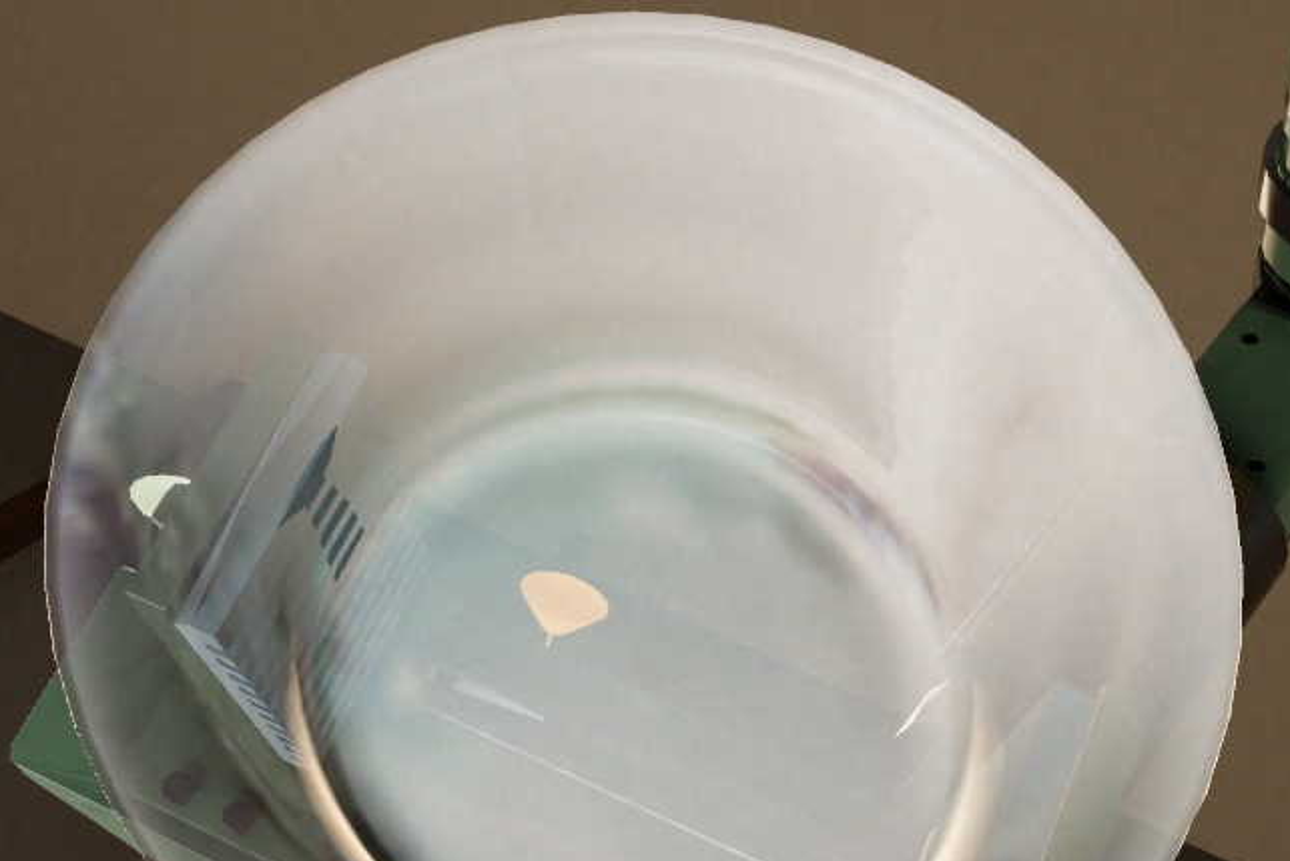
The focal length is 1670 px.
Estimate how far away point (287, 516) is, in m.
0.12
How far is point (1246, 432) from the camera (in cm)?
47.7
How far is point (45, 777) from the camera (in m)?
0.21
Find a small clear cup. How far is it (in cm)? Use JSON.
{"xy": [781, 593], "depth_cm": 14.5}
